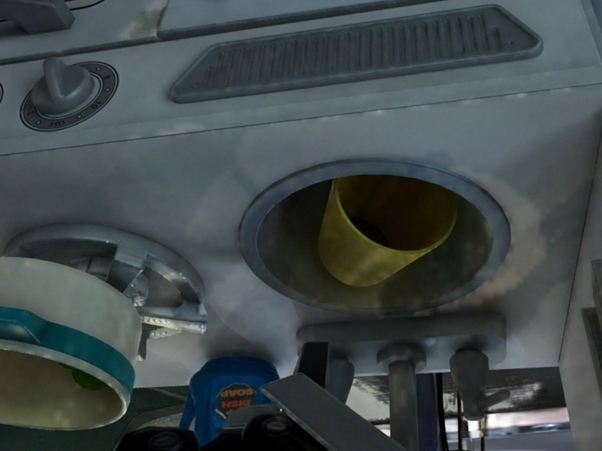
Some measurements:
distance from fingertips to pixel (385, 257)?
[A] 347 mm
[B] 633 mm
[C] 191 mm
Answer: C
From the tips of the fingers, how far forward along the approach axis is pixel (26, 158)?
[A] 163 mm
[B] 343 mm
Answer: A
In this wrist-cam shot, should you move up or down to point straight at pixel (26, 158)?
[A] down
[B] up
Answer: B
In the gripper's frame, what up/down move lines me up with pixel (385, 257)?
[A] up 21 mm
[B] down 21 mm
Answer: B
